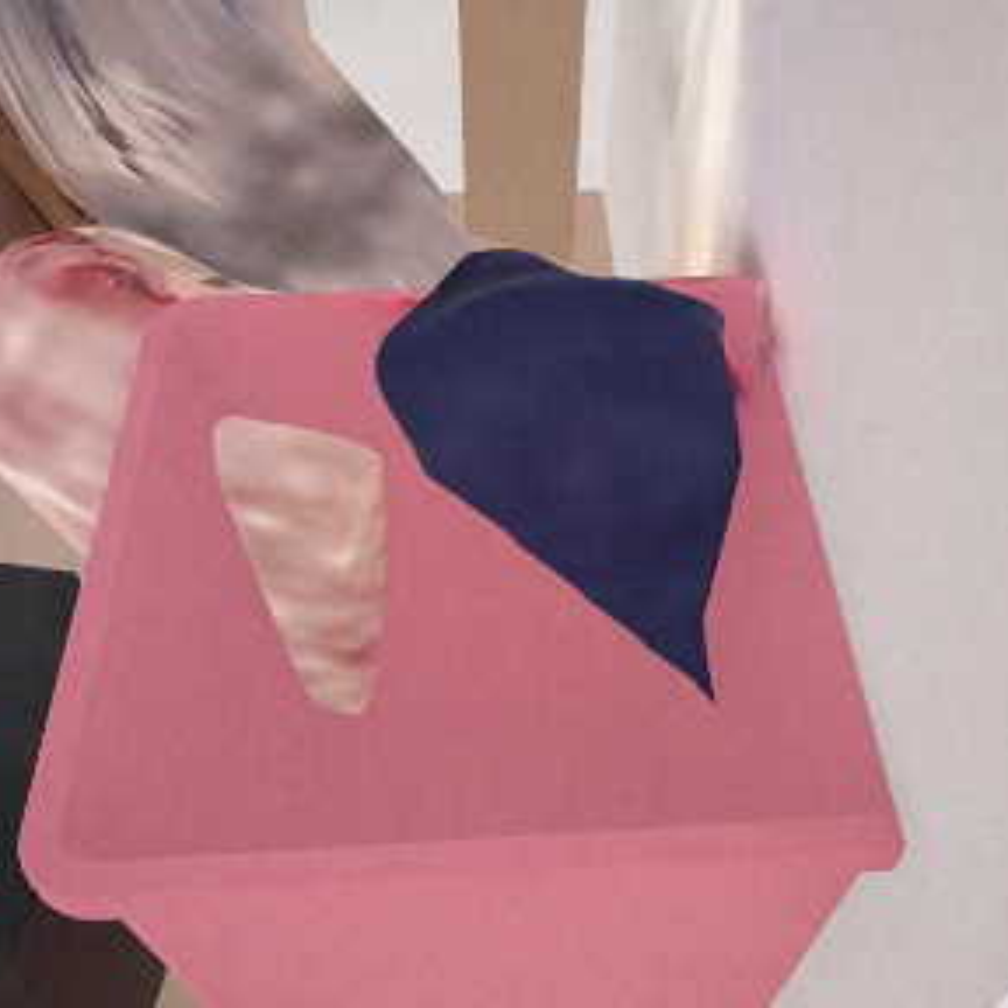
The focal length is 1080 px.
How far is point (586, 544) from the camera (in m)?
0.53
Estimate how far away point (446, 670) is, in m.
0.79
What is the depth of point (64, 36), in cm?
55.4
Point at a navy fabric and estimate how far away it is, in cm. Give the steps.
Position in the image: (582, 411)
Edge pixels: (525, 551), (717, 312)
Size in pixels = sqrt((717 - 525)^2 + (551 - 312)^2) = 307 px
Actual size: about 15.0 cm
Depth = focal length * actual size / size in pixels = 1080 * 15.0 / 307 = 52.8 cm
